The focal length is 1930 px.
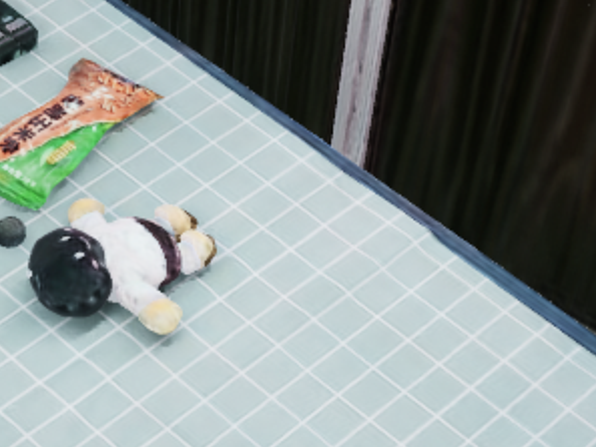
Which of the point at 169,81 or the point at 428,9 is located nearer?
the point at 169,81

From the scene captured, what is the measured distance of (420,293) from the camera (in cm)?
185.1

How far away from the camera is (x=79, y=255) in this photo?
173.9cm

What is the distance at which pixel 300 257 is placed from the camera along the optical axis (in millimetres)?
1868

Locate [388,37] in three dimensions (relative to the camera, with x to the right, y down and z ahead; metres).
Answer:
(0.112, -0.232, 2.395)

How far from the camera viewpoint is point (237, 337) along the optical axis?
179.2cm

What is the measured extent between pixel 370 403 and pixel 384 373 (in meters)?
0.039

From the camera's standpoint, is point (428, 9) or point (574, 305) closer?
point (428, 9)

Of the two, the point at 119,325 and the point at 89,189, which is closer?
the point at 119,325

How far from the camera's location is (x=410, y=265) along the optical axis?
187.5 cm

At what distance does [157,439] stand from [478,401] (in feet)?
0.979

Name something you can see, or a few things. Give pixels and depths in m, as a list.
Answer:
- plush doll [167,249]: 1.801 m

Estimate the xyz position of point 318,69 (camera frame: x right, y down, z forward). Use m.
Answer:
(0.026, -0.201, 2.511)

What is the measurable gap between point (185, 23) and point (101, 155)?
77.0cm

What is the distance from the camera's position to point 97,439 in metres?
1.697

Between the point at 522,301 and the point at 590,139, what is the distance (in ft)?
1.928

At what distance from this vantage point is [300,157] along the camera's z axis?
1.962 metres

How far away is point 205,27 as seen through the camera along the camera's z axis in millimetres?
2647
